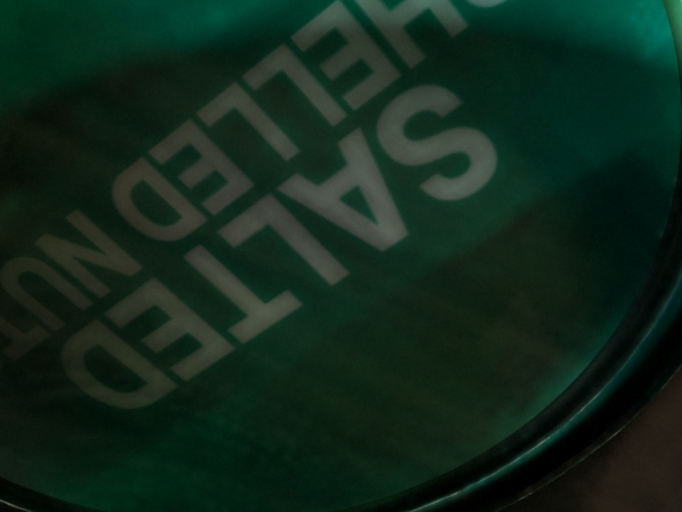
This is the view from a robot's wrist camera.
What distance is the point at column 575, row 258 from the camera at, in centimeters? 7.9 cm
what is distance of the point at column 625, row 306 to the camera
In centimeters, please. 8.2 cm
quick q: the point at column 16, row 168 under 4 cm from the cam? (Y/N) N
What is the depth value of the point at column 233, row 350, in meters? 0.082 m
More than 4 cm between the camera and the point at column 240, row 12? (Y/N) Y
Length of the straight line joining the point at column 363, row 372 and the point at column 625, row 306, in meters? 0.023 m
